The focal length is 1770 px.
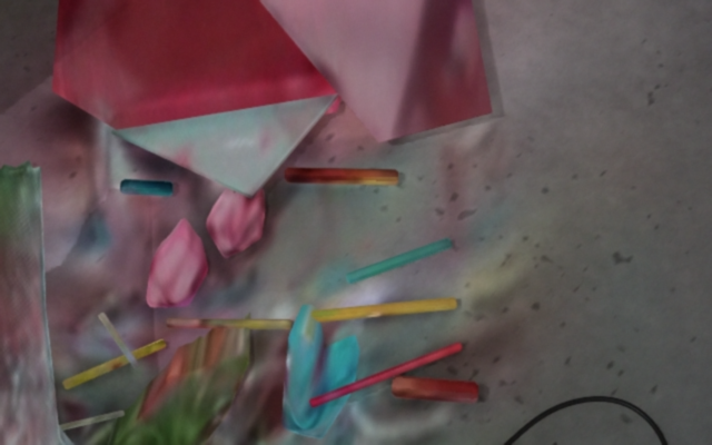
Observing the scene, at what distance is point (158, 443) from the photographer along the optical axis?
119.3 centimetres

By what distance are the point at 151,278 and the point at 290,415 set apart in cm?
15.4

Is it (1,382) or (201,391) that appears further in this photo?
(201,391)

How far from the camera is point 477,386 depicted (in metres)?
1.23

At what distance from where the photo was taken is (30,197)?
3.965 ft

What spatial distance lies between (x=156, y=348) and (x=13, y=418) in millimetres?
161

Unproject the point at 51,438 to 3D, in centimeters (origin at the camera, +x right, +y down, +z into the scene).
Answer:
(-19.1, 13.6, 111.1)

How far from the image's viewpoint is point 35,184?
121.4 centimetres

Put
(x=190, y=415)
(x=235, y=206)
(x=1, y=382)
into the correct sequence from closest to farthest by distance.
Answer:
(x=1, y=382)
(x=190, y=415)
(x=235, y=206)

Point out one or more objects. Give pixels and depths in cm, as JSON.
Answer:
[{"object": "light blue scraps", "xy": [304, 366], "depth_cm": 123.0}, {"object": "pink petal", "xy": [166, 288], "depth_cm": 127.1}]

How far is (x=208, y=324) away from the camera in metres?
1.27

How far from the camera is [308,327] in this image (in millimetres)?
1255

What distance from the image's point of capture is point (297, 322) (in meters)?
1.26

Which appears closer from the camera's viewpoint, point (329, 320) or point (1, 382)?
point (1, 382)

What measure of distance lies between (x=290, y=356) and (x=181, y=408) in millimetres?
86

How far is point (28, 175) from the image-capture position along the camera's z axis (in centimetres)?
121.8

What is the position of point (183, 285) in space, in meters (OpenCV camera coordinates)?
(-0.125, 0.045, 1.277)

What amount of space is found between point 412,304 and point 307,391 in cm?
10.9
